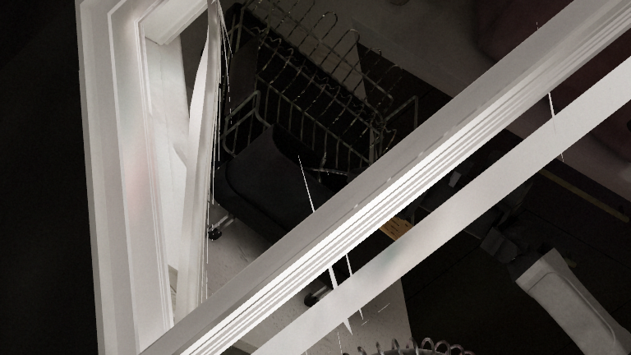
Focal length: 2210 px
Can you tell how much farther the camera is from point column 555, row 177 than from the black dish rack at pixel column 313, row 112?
About 2.6 ft
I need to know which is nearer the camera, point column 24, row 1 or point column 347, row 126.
Point column 24, row 1
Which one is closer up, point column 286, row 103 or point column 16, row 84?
Point column 16, row 84
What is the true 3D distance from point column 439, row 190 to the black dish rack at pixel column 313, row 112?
About 1.7 ft
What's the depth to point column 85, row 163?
About 9.2 ft
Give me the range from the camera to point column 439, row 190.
About 10.1 ft
